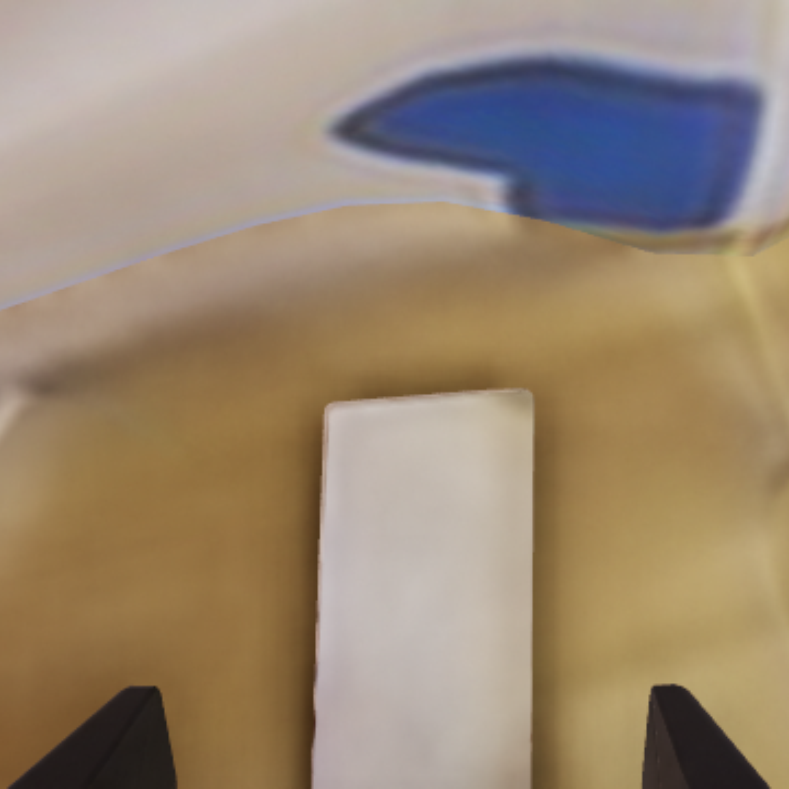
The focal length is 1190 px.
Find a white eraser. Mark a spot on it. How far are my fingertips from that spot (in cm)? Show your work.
Where the fingertips would meet: at (408, 734), depth ≈ 11.1 cm
White eraser: at (448, 623), depth ≈ 13.5 cm
Ahead = object depth - fingertip depth = 13.5 - 11.1 = 2.4 cm
Right of the fingertips ≈ 0.3 cm
Down from the fingertips ≈ -0.6 cm
Distance = sqrt(ahead^2 + right^2 + down^2) = sqrt(2.4^2 + 0.3^2 + (-0.6)^2) = 2.5 cm
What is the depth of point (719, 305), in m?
0.153
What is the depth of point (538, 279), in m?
0.154
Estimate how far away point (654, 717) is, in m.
0.106
